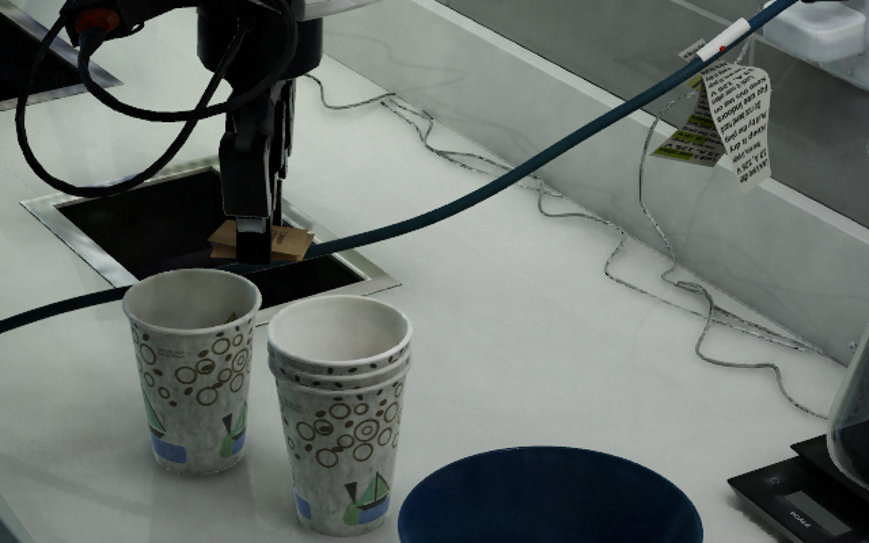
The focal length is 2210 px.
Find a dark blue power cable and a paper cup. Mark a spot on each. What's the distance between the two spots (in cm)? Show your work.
Dark blue power cable: pixel (737, 109), depth ≈ 146.9 cm
Paper cup: pixel (198, 418), depth ≈ 142.4 cm
Offset across the image ≈ 40.7 cm
Depth offset = 146.9 - 142.4 = 4.5 cm
Straight-line distance = sqrt(offset across the image^2 + depth offset^2) = sqrt(40.7^2 + 4.5^2) = 40.9 cm
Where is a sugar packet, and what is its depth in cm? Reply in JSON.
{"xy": [288, 245], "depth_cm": 137.2}
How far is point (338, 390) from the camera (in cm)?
132.1
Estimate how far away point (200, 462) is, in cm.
144.2
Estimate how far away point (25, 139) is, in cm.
122.7
